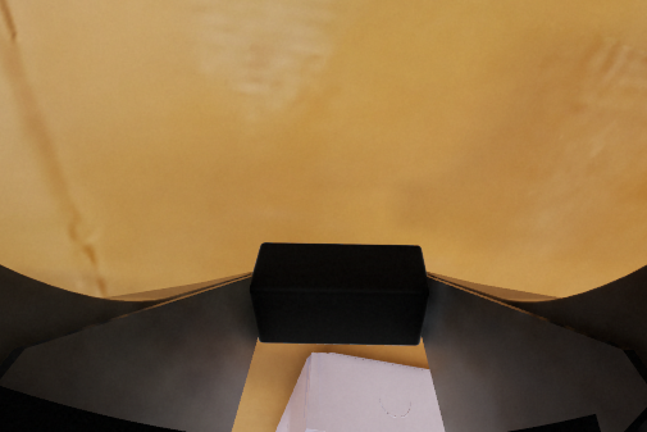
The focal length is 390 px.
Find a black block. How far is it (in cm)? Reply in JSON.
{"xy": [359, 285], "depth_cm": 10.7}
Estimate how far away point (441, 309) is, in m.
0.095
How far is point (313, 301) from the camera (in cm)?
10.8
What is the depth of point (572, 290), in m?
0.222
